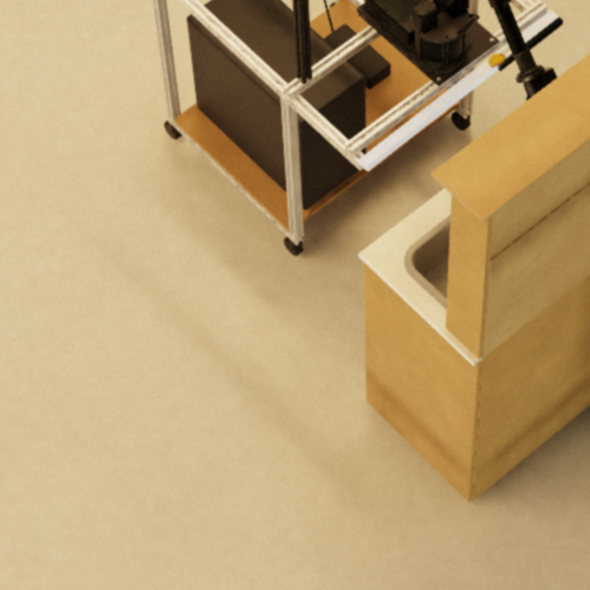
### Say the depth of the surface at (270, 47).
4.37 meters

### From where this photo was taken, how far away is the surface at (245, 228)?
4.62 meters

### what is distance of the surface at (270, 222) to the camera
4.62 meters

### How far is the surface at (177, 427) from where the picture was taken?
4.40 meters

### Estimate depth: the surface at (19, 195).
4.68 meters

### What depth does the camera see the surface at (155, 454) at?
4.37 meters

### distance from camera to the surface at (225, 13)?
4.41 meters

